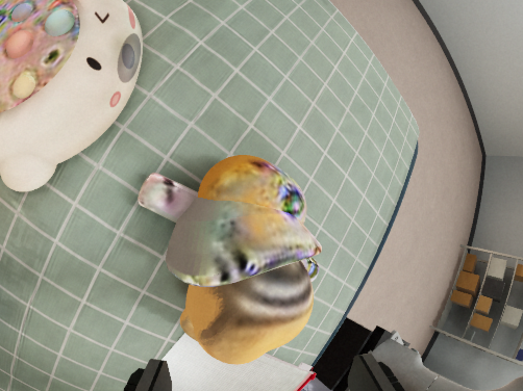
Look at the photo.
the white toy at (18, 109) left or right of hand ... left
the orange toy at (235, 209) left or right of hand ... left
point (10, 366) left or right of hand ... left
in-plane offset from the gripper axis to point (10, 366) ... left 269 mm / down 107 mm
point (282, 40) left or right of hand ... right
